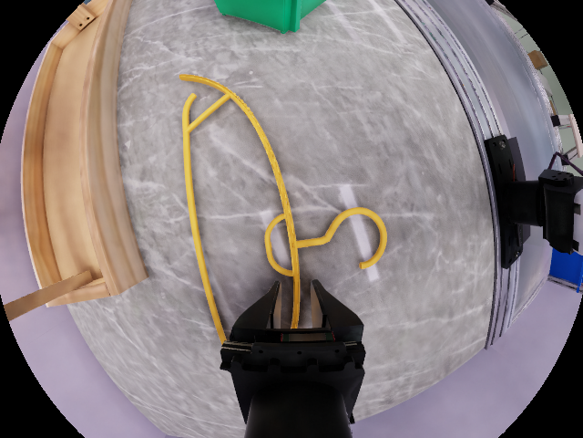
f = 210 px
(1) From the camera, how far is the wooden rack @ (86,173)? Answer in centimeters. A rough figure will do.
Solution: ~12 centimeters
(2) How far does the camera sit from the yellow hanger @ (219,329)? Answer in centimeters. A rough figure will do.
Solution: ~19 centimeters
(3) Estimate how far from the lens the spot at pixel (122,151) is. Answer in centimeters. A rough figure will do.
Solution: ~18 centimeters
